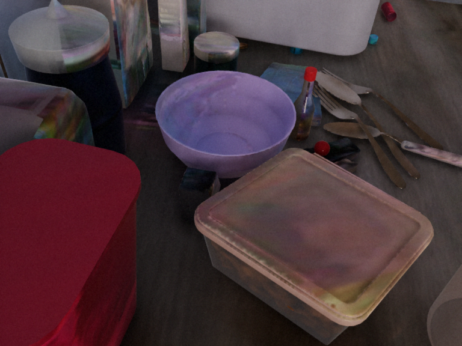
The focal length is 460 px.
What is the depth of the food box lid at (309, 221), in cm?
36.4
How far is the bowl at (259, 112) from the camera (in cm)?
50.1
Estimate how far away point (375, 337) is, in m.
0.379
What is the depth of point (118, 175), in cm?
28.4
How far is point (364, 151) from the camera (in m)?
0.547
